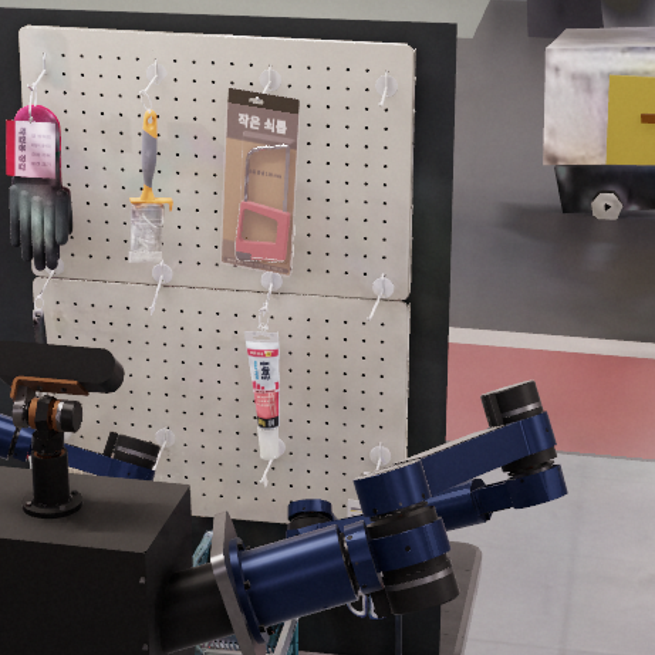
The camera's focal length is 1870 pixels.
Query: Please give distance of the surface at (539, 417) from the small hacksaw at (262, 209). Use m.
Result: ~0.59 metres
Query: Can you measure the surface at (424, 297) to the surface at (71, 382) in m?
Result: ~0.88 metres
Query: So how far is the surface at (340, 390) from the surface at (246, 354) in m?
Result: ~0.16 metres
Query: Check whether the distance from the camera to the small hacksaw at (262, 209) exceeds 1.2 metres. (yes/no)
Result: yes
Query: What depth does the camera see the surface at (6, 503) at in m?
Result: ~2.22 metres
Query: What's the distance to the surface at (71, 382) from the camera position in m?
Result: ~2.16 metres
